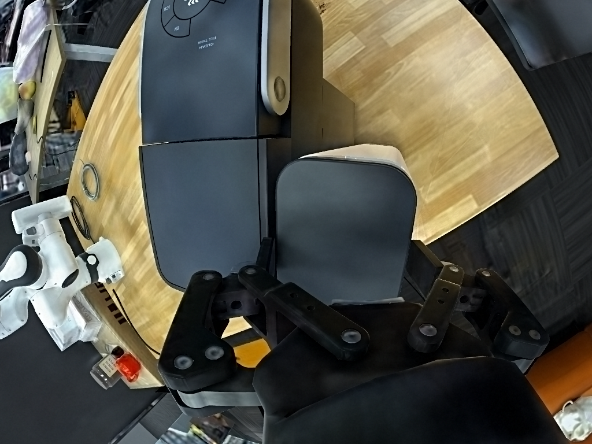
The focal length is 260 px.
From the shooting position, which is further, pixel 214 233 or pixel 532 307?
pixel 532 307

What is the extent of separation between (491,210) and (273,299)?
124.3 cm

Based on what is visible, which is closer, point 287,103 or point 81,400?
point 287,103

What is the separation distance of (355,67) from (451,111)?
0.17 m

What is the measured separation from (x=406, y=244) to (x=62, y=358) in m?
1.96

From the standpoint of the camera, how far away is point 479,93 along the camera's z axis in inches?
12.06

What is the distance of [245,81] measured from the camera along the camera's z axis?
13.0 cm

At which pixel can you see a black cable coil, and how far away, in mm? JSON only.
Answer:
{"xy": [85, 222], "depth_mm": 853}

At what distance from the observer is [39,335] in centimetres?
93.9

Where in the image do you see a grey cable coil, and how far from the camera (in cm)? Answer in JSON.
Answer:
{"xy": [82, 178], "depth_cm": 77.0}

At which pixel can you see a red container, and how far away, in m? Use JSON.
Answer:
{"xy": [124, 363], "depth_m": 0.895}

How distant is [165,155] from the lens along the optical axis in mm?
169

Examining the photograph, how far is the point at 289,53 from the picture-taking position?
5.77 inches

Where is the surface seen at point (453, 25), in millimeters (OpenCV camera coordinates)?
(255, -318, 281)

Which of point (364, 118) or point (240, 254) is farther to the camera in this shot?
point (364, 118)

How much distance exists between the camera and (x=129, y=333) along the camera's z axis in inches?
40.34

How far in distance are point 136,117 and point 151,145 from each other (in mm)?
567

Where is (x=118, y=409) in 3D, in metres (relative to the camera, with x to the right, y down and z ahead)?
(-1.195, 1.257, 1.137)

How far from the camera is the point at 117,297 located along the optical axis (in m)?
0.89

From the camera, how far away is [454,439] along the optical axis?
2.3 cm
